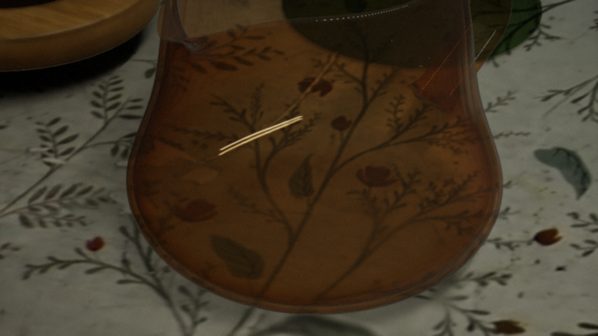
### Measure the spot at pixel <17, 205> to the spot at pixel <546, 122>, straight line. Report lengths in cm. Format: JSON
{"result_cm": 17}

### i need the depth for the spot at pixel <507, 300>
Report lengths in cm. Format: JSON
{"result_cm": 41}

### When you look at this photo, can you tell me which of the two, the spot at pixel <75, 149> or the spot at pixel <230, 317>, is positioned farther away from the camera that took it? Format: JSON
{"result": "spot at pixel <75, 149>"}

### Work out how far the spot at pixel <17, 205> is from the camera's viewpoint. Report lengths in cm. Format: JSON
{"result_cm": 44}

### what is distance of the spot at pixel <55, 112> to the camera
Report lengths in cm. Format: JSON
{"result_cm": 49}

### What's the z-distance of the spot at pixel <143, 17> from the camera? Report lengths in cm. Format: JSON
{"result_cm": 50}

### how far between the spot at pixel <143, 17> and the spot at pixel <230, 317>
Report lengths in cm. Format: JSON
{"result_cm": 14}

